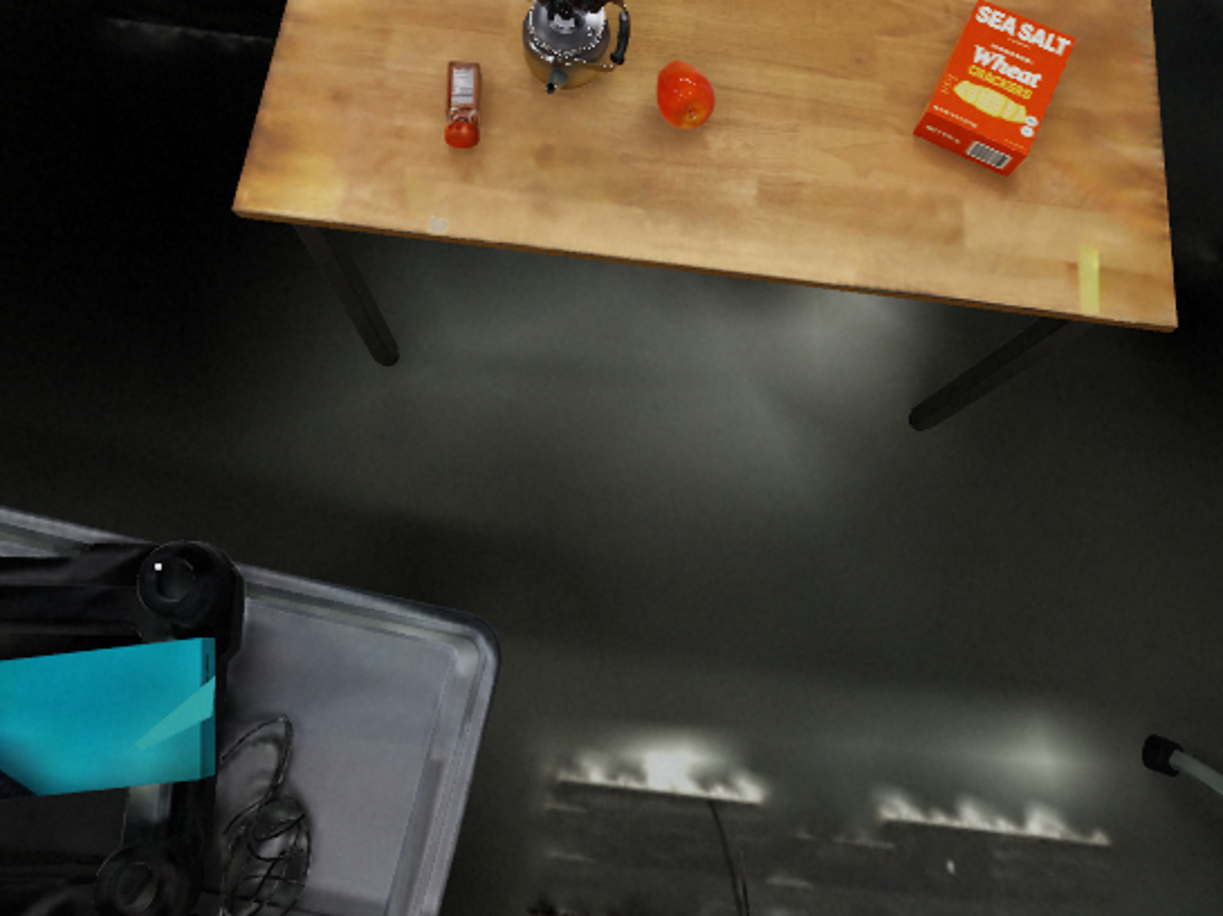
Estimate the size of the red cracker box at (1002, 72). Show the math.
Physical size ≈ 20.5 cm
Edges: (964, 156), (1027, 18)
Size in the image = sqrt((1027 - 964)^2 + (156 - 18)^2) = 152 px
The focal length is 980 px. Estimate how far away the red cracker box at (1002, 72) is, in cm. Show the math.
Depth = focal length * physical size / size in the image = 980 * 20.5 / 152 = 132.2 cm
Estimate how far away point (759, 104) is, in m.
1.31
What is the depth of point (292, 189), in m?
1.23
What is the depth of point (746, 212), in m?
1.25
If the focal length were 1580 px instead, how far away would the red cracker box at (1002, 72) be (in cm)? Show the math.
Depth = focal length * physical size / size in the image = 1580 * 20.5 / 152 = 213.1 cm
